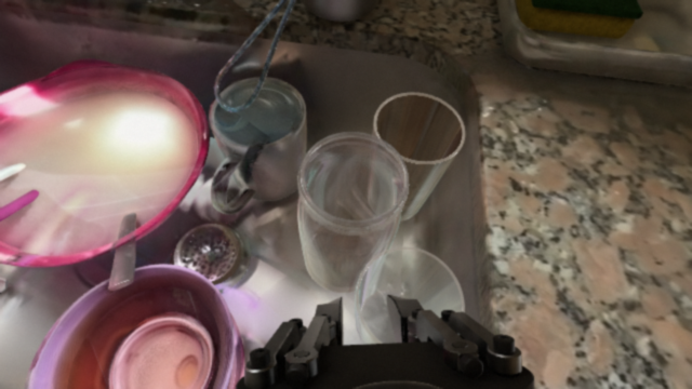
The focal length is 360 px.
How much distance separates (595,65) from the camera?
0.264 m

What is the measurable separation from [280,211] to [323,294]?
0.298ft

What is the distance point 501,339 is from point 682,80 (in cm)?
28.7

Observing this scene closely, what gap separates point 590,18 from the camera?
28.1 centimetres

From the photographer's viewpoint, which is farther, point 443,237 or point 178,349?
point 443,237

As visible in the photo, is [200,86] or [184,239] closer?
[184,239]

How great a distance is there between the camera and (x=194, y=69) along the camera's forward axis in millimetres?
340

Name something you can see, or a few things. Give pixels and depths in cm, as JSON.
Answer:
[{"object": "grey utensil", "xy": [124, 272], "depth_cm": 22.6}, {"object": "clear jar", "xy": [362, 201], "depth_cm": 29.7}, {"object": "pink basin", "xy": [143, 136], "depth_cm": 31.4}]

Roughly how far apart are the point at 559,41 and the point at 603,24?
7.3cm

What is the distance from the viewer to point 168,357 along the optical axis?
0.248 metres

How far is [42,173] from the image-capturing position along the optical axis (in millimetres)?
291

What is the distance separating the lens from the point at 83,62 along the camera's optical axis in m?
0.331

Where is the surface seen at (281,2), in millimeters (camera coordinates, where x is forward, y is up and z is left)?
(215, 115, 39)

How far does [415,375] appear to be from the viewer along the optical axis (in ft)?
0.371

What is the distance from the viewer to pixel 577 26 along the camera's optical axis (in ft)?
0.942

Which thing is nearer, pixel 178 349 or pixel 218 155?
pixel 178 349

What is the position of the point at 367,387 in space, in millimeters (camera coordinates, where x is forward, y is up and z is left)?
(87, -47, -5)

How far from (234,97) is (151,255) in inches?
6.19
